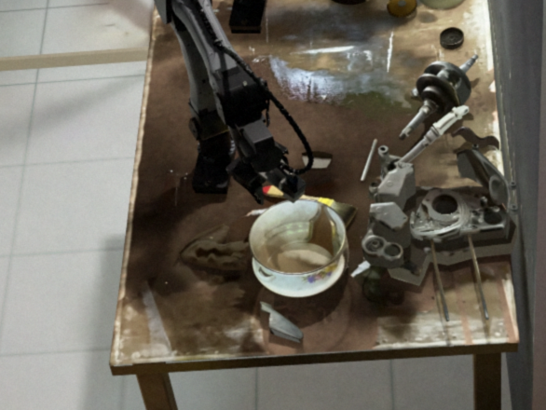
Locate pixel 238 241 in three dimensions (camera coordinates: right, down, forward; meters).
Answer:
(-0.064, 0.069, 3.017)

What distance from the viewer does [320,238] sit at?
3003 mm

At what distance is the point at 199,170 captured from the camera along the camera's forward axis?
312.7cm

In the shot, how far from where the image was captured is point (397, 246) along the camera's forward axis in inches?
113.30

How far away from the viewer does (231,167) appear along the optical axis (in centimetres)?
288.0

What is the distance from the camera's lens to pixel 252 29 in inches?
133.78

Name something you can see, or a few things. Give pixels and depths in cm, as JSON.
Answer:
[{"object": "folded pale grey scrap", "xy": [281, 327], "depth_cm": 285.5}, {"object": "grey crankcase", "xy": [400, 207], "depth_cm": 297.5}, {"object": "crumpled olive-brown rag", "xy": [214, 256], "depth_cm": 298.2}, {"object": "steel crankshaft", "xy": [442, 79], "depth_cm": 311.6}, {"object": "enamel bowl", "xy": [279, 248], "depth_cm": 300.4}]

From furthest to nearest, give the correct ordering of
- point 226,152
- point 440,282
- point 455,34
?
point 455,34, point 226,152, point 440,282

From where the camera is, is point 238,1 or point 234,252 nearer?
point 234,252

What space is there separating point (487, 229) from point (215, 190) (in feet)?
1.77

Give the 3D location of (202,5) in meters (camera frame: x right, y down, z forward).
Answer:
(-0.122, -0.348, 2.808)

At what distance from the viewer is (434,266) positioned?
2871 millimetres

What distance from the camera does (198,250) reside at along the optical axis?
9.828 feet

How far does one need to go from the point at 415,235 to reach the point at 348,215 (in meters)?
0.16

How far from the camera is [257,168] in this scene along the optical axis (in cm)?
275.8

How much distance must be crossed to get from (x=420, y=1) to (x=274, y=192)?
61.9 cm

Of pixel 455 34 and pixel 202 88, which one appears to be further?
pixel 455 34

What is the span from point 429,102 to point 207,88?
448mm
